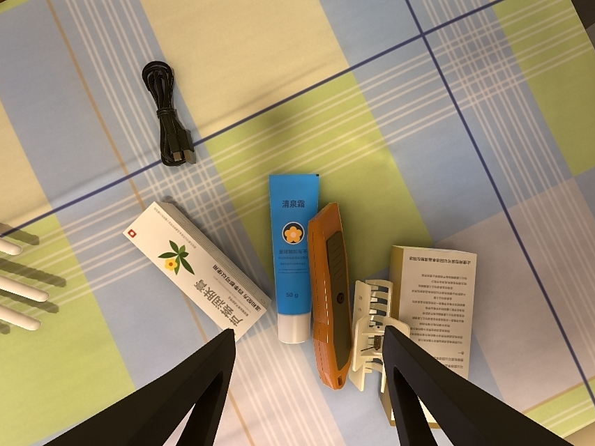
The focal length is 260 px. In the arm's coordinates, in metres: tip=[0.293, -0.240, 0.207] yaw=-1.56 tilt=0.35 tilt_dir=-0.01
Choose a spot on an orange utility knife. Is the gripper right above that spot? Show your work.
Orange utility knife: at (324, 275)
Going straight down, the gripper lands at: (310, 280)
Offset right in the picture ≈ 0.011 m
Offset up in the picture ≈ 0.007 m
Picture right, in the arm's axes = (cos(yaw), sin(yaw)) = (cos(-1.56), sin(-1.56)) = (0.011, -1.000)
Picture up, in the arm's axes = (-sin(yaw), cos(yaw)) = (1.000, 0.011)
Move = offset right × picture right + offset up × picture up = 0.011 × (0.011, -1.000) + 0.007 × (1.000, 0.011) = (0.007, -0.011) m
Target = tip + move = (0.293, -0.240) + (0.007, -0.011) = (0.300, -0.251) m
Length of the move = √(0.007² + (-0.011)²) = 0.013 m
Lined up (within 0.02 m)? 0.013 < 0.02, so yes
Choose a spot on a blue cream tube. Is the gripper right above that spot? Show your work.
Blue cream tube: at (287, 248)
Going straight down, the gripper lands at: (310, 280)
Offset right in the picture ≈ -0.020 m
Offset up in the picture ≈ 0.026 m
Picture right, in the arm's axes = (cos(yaw), sin(yaw)) = (cos(-1.56), sin(-1.56)) = (0.011, -1.000)
Picture up, in the arm's axes = (-sin(yaw), cos(yaw)) = (1.000, 0.011)
Move = offset right × picture right + offset up × picture up = -0.020 × (0.011, -1.000) + 0.026 × (1.000, 0.011) = (0.026, 0.020) m
Target = tip + move = (0.293, -0.240) + (0.026, 0.020) = (0.319, -0.220) m
Length of the move = √(0.026² + 0.020²) = 0.033 m
Lined up (within 0.02 m)? 0.033 ≥ 0.02, so no
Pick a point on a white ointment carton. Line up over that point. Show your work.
White ointment carton: at (150, 231)
Going straight down, the gripper lands at: (310, 280)
Offset right in the picture ≈ -0.129 m
Offset up in the picture ≈ 0.037 m
Picture right, in the arm's axes = (cos(yaw), sin(yaw)) = (cos(-1.56), sin(-1.56)) = (0.011, -1.000)
Picture up, in the arm's axes = (-sin(yaw), cos(yaw)) = (1.000, 0.011)
Move = offset right × picture right + offset up × picture up = -0.129 × (0.011, -1.000) + 0.037 × (1.000, 0.011) = (0.036, 0.129) m
Target = tip + move = (0.293, -0.240) + (0.036, 0.129) = (0.329, -0.111) m
Length of the move = √(0.036² + 0.129²) = 0.134 m
Lined up already (within 0.02 m)? 0.134 ≥ 0.02, so no
